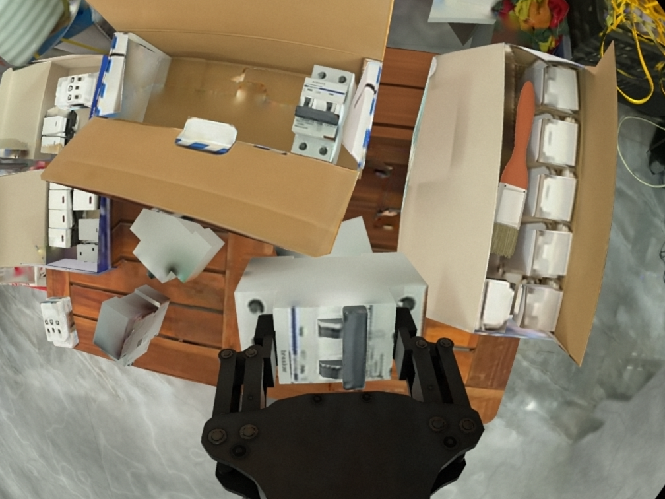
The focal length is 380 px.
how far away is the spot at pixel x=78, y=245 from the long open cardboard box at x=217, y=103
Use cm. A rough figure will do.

25 cm

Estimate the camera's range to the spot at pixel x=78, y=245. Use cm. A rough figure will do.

41 cm

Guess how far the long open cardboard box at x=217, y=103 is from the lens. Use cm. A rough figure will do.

40 cm

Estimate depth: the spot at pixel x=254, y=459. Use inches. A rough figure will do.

4 in

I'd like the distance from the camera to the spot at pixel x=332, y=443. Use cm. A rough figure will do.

10 cm

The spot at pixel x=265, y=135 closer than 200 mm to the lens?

no

